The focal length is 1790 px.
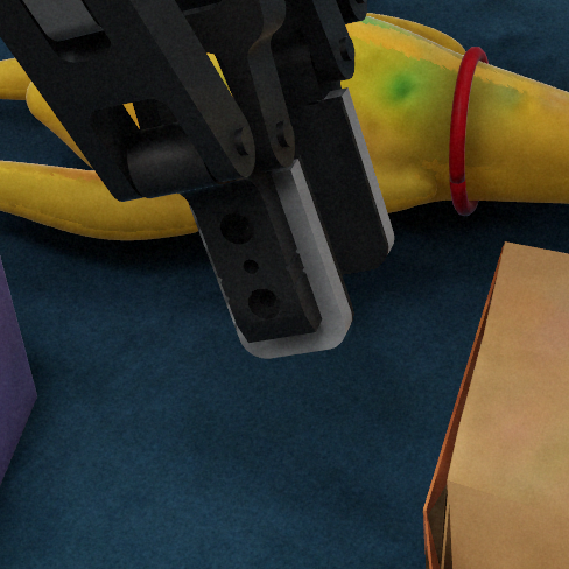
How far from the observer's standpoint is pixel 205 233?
0.330 metres

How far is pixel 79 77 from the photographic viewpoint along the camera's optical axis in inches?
11.39

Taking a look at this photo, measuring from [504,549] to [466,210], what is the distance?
171 mm

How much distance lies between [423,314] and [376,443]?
0.157 feet

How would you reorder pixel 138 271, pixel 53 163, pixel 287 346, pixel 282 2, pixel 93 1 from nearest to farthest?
pixel 93 1 < pixel 282 2 < pixel 287 346 < pixel 138 271 < pixel 53 163

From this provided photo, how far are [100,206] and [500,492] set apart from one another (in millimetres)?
193

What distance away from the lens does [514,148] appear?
1.592 ft

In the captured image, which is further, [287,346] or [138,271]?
[138,271]

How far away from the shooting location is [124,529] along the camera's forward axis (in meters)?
0.449

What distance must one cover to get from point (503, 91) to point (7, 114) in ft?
0.562

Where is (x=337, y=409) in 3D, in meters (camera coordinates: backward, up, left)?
(-0.471, -0.033, -0.014)

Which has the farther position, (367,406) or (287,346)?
(367,406)

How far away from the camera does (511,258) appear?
38.2 cm

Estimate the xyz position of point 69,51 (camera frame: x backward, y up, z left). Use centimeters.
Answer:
(-28.8, 3.7, 3.5)

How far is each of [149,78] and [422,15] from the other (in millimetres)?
315

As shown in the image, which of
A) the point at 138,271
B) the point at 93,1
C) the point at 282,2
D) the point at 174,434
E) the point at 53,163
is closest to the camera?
the point at 93,1

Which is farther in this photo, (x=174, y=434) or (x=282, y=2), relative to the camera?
(x=174, y=434)

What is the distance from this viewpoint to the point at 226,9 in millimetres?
312

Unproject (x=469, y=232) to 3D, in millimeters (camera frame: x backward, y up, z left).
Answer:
(-514, 15, -53)

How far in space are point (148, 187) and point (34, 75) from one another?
0.099 ft

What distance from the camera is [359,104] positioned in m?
0.480

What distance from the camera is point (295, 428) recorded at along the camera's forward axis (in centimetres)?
46.7

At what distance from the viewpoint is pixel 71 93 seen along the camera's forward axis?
29.2 centimetres
